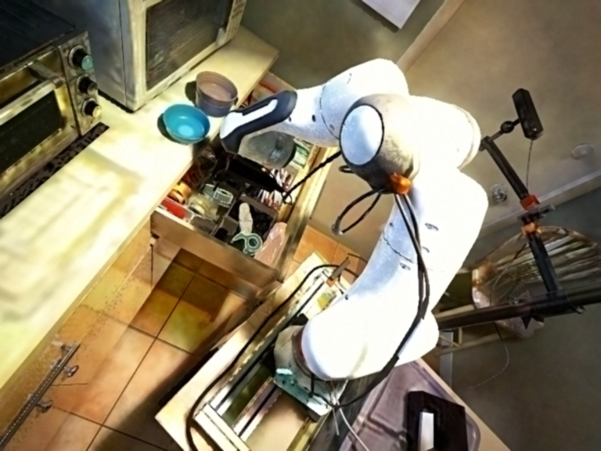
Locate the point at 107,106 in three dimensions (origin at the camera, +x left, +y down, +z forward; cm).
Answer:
(49.2, -30.4, 75.3)

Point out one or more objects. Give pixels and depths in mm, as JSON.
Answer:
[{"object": "pinkish plastic pouch", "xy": [275, 236], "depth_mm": 935}, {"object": "blue bowl", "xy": [181, 124], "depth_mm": 818}, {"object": "open wooden drawer", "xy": [163, 228], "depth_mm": 829}]

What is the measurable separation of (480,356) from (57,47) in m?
2.234

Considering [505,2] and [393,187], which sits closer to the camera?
[393,187]

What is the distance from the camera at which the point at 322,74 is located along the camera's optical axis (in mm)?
1175

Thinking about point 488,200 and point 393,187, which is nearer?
point 393,187

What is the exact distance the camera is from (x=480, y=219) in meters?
0.346

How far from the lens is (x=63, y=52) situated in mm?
500

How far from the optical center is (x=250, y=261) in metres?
0.809

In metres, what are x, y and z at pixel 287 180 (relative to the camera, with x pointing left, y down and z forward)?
(0.049, -0.169, 1.113)

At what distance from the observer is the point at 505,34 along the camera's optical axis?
2.965ft

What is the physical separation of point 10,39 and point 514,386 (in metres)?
2.189

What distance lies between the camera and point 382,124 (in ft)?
1.059

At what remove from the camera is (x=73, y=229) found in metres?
0.605

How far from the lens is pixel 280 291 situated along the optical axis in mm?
897

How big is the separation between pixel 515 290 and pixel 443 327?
3.389 feet

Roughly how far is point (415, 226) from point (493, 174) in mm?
1196
